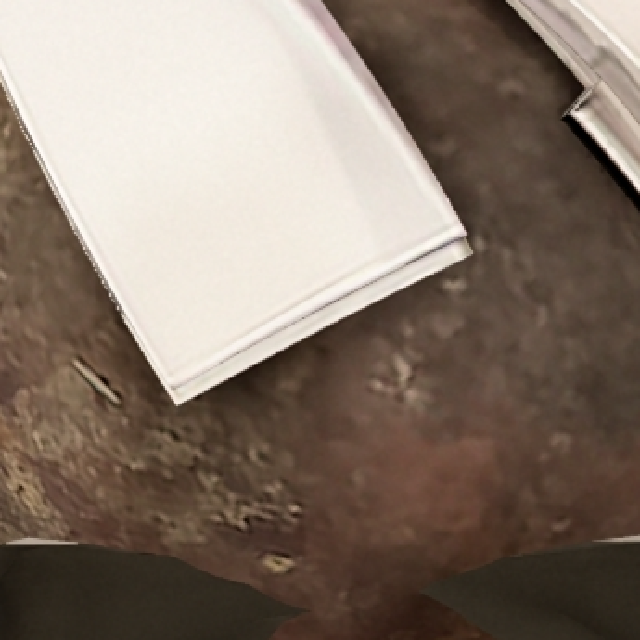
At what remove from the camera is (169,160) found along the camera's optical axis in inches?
2.97

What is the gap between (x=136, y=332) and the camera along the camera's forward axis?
8.3cm

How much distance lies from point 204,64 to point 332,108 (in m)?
0.021

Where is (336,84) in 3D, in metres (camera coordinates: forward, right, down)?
(0.071, 0.002, -0.034)

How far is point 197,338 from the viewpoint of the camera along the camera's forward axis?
8.0 cm

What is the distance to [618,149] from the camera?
69mm

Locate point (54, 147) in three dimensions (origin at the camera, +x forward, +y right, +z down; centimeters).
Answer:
(7.6, -4.3, -3.0)

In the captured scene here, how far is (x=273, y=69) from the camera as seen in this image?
0.235 ft

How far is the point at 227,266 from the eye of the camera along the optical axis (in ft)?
0.255

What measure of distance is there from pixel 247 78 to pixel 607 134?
54mm

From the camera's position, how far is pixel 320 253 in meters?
0.076

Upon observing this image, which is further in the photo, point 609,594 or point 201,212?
point 201,212

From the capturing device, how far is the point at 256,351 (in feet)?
0.268

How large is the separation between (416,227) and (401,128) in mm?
15

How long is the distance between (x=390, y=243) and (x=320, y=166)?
0.050ft

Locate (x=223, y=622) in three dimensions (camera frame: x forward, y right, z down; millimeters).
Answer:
(15, -3, 10)

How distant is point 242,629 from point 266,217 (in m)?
0.066

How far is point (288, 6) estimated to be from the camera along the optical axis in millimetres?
69

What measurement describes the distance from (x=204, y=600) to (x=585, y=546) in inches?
0.51
